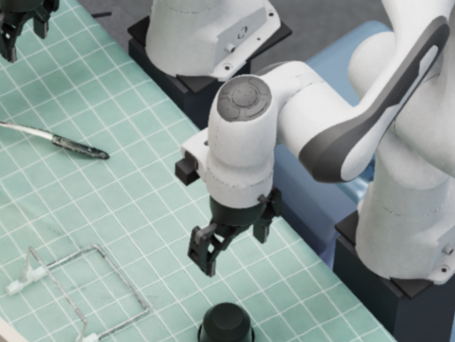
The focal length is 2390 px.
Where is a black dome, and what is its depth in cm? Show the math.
Position in the image: (221, 335)
Opposite edges: (201, 330), (251, 330)
Apparent span = 251 − 201 = 50 px
Real span ≈ 7.3 cm
Distance from the camera = focal length × real span / apparent span = 2390 × 7.3 / 50 = 348.9 cm
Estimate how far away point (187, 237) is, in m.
3.616
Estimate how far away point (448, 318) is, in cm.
374.5
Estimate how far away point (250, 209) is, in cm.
314.4
